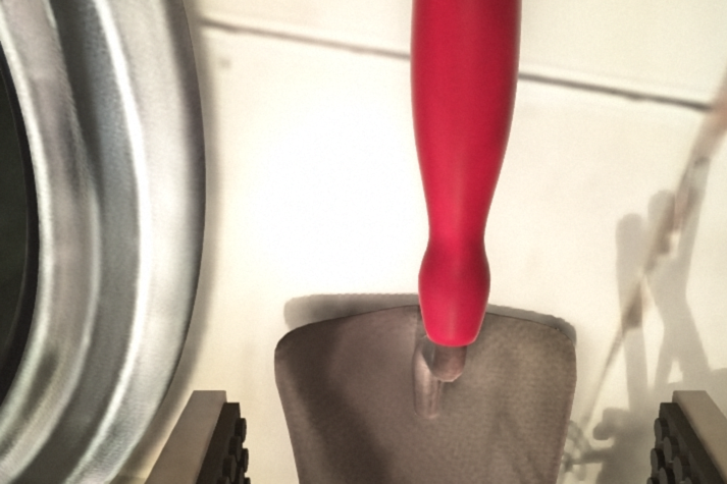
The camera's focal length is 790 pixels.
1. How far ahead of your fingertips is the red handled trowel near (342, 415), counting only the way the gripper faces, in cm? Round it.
9
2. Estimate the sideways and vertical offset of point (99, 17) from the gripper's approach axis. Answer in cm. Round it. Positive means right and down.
[-7, -5]
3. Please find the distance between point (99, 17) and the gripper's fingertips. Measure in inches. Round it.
5
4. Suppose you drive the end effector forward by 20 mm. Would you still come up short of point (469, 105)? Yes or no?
Yes.
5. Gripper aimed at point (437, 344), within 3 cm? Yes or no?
Yes.
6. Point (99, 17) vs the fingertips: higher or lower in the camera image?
Higher.
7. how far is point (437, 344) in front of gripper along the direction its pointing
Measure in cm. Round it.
5
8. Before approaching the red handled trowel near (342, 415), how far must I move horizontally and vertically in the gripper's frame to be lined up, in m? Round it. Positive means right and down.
[-0.02, 0.05]
